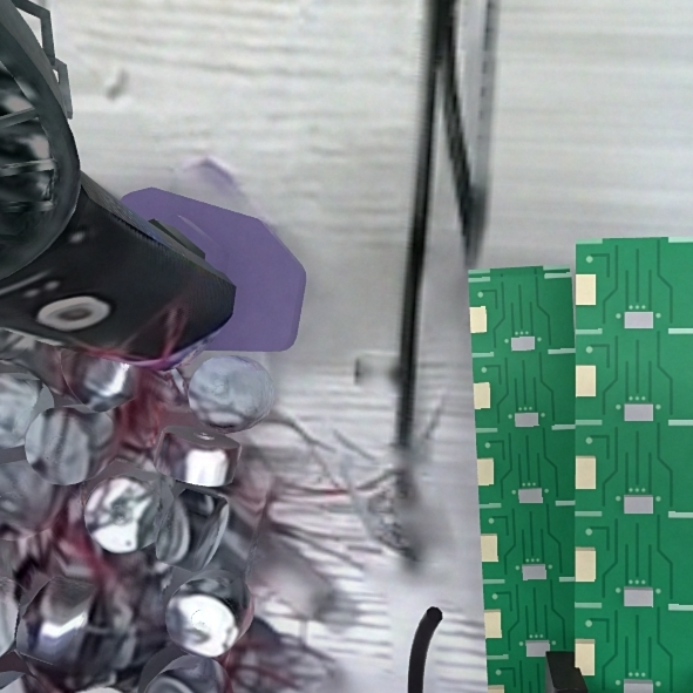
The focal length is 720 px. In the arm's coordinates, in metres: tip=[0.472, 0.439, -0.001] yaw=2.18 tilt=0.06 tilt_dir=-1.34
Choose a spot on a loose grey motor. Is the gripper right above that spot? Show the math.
Loose grey motor: at (65, 441)
Spot straight below the gripper: (605, 626)
Offset right in the image ≈ -0.164 m
Offset up in the image ≈ 0.058 m
Image right, in the arm's axes = (cos(yaw), sin(yaw)) = (cos(2.18), sin(2.18)) = (-0.572, 0.820)
Image up, in the arm's axes = (-sin(yaw), cos(yaw)) = (-0.820, -0.572)
Move = offset right · image right + offset up · image up = -0.164 · (-0.572, 0.820) + 0.058 · (-0.820, -0.572) = (0.046, -0.168) m
New position = tip + move = (0.472, 0.439) + (0.046, -0.168) = (0.518, 0.271) m
Length of the move = √(0.046² + (-0.168)²) = 0.174 m
Lined up (within 0.02 m)? 0.174 ≥ 0.02, so no
